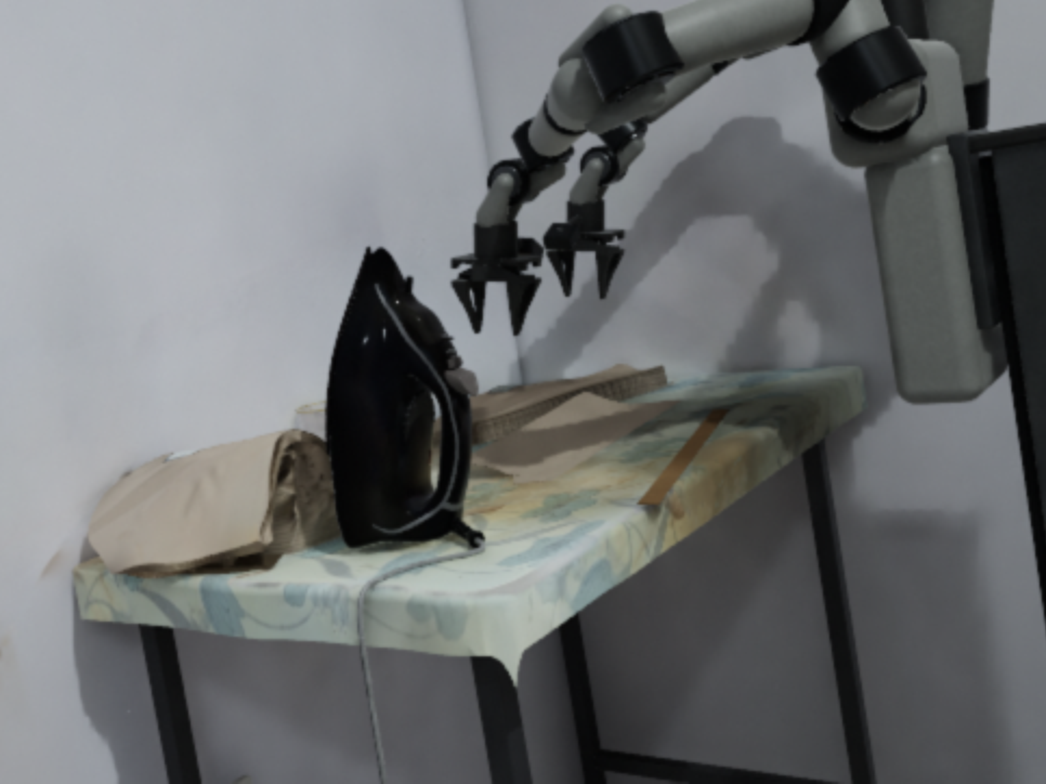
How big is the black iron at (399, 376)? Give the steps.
Actual size ~ 29.3 cm
Edges: (395, 262), (407, 541)
Size in the image = sqrt((407 - 395)**2 + (541 - 262)**2) = 279 px
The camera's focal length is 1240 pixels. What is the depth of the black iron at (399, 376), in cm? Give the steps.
Distance = focal length * actual size / size in the image = 1240 * 29.3 / 279 = 130.2 cm
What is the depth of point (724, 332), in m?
2.066
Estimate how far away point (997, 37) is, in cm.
174.8
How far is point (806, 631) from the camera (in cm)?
205.9
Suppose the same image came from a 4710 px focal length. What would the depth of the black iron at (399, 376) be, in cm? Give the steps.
Distance = focal length * actual size / size in the image = 4710 * 29.3 / 279 = 494.6 cm
